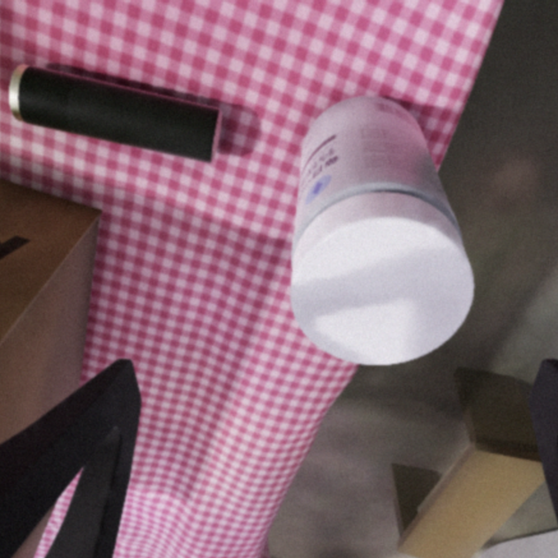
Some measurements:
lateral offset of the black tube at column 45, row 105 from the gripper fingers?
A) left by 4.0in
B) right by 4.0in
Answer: A
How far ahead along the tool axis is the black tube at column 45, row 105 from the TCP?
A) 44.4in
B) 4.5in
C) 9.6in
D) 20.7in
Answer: B
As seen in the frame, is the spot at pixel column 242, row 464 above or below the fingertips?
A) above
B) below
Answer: B
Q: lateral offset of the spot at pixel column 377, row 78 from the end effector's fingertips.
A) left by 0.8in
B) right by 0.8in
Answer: B
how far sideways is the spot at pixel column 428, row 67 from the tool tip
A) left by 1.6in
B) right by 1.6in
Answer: B
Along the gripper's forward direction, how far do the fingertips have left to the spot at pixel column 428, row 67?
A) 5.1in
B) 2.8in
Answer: A
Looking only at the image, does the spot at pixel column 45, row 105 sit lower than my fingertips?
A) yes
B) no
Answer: B
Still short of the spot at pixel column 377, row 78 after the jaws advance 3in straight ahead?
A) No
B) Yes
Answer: B
